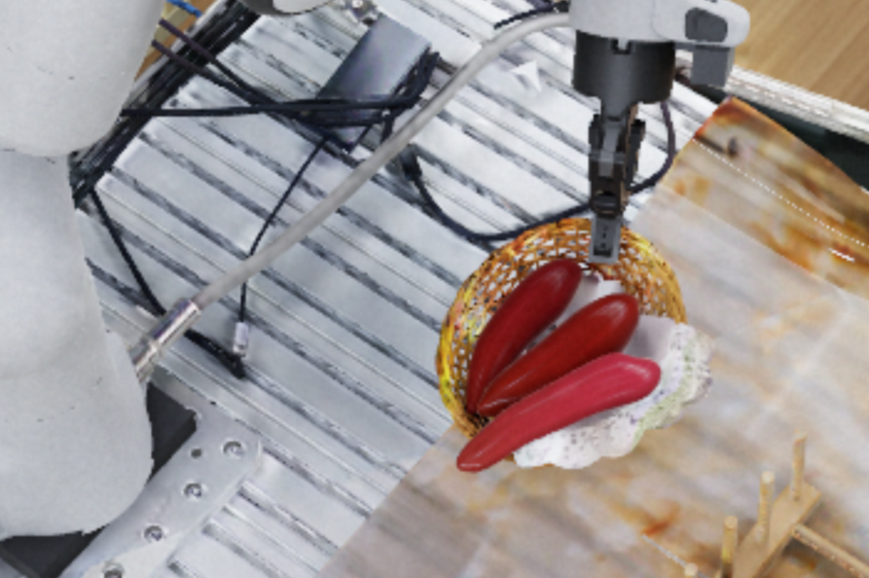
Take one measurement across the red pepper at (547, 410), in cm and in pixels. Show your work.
True size ≈ 15.2 cm
Opposite edges: (464, 447), (657, 362)
Size in the image = √((657 - 464)² + (447 - 362)²) = 211 px
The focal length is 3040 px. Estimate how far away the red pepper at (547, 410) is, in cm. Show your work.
Depth = focal length × true size / size in the image = 3040 × 15.2 / 211 = 219.0 cm
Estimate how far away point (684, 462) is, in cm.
226.3
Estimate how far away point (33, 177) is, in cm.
196.7
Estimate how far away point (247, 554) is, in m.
2.259
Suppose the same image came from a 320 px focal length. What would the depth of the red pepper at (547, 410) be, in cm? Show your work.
Depth = focal length × true size / size in the image = 320 × 15.2 / 211 = 23.1 cm
